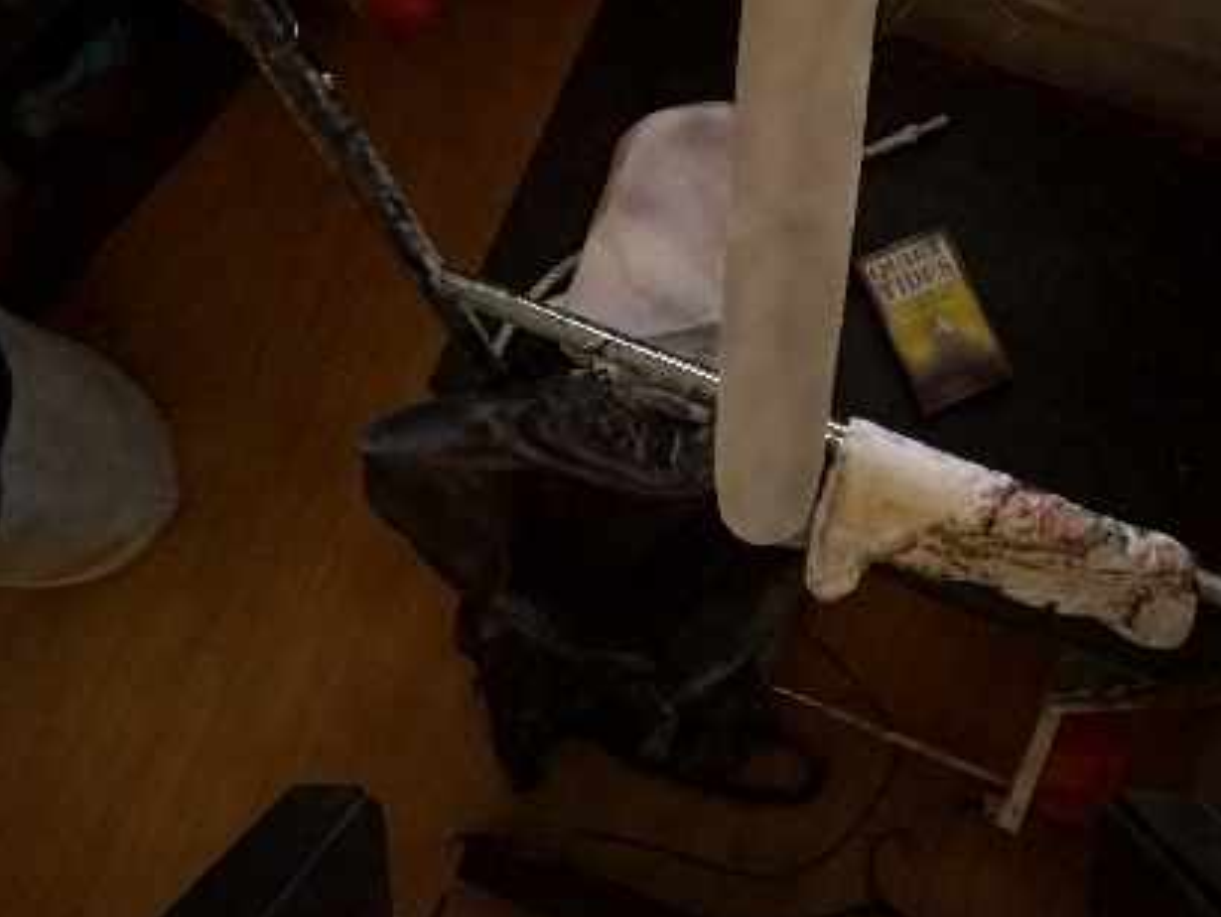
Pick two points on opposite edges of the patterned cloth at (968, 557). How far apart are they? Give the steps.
Actual span: about 26.3 cm
Endpoints: (819, 500), (1181, 639)
Span in the image = sqrt((1181 - 819)^2 + (639 - 500)^2) = 388 px
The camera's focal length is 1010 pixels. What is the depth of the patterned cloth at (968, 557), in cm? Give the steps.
Distance = focal length * actual span / span in the image = 1010 * 26.3 / 388 = 68.5 cm
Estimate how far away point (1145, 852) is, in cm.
6.5
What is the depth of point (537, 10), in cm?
163.2
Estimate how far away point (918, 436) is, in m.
1.08
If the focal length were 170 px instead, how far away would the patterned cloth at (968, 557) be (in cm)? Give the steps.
Distance = focal length * actual span / span in the image = 170 * 26.3 / 388 = 11.5 cm
